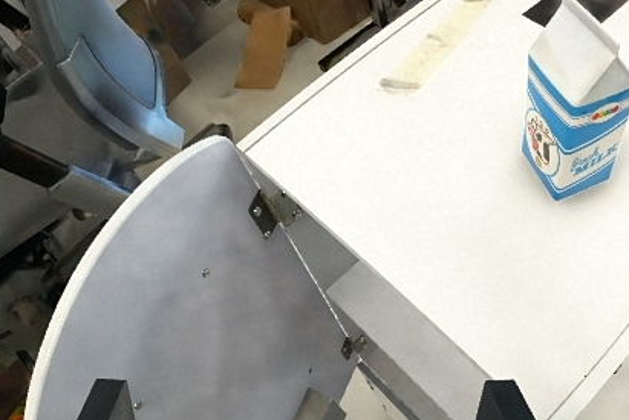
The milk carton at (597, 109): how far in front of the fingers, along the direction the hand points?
111 millimetres.

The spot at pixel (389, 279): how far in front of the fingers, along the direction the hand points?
143 millimetres.

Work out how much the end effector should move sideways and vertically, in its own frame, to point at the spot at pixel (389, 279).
Right: 46 millimetres, then down: 42 millimetres.

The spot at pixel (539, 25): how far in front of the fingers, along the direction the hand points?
263 millimetres.

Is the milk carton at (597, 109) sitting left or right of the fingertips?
Right.

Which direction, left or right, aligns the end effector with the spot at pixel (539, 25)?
Right.

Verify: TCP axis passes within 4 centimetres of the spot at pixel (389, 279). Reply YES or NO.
NO.

